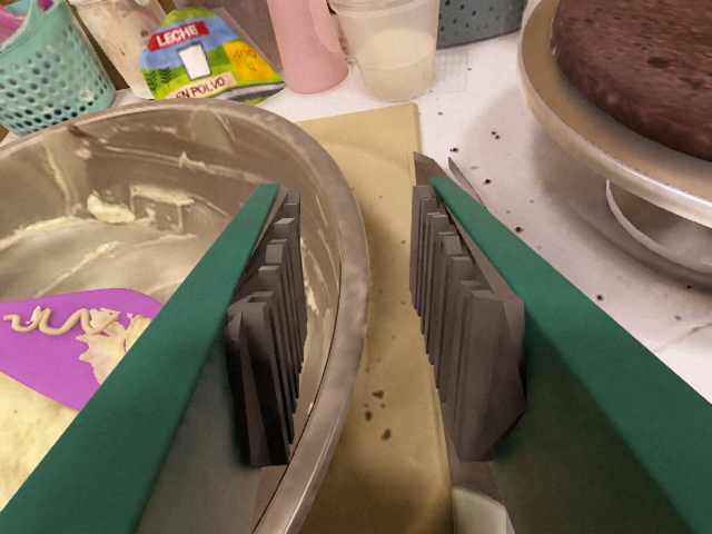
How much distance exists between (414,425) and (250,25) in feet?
1.596

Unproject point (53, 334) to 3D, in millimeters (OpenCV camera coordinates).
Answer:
(-203, 45, 274)

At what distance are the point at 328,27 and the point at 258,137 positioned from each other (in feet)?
0.931

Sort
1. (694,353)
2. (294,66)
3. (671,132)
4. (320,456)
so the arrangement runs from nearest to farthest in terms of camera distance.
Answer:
(320,456), (671,132), (694,353), (294,66)

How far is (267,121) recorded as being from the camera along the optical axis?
234 millimetres

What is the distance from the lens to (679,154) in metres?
0.173

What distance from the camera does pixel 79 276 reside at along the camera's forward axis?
33.4 centimetres

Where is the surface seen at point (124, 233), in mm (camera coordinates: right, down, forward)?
(-190, -28, 335)

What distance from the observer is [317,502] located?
0.231 metres

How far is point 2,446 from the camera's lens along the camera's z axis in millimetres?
256

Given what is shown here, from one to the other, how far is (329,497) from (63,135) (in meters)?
0.301

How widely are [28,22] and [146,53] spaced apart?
13.3 cm

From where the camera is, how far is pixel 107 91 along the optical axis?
22.64 inches

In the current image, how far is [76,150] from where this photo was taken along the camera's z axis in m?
0.298

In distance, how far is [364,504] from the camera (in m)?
0.225

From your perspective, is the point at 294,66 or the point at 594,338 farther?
the point at 294,66

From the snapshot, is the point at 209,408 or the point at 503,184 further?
the point at 503,184
